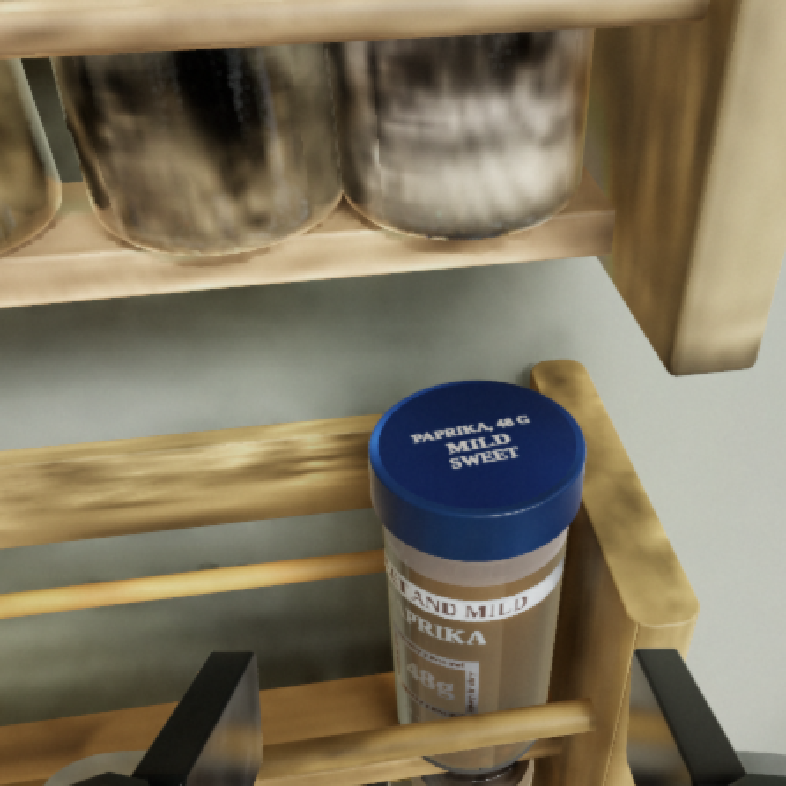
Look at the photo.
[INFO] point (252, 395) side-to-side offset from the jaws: Left: 2.2 in
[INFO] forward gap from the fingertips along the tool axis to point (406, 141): 0.3 in
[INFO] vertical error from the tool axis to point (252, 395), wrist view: Up: 1.4 in
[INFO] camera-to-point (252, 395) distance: 9.3 in
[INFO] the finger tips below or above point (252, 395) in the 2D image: Below
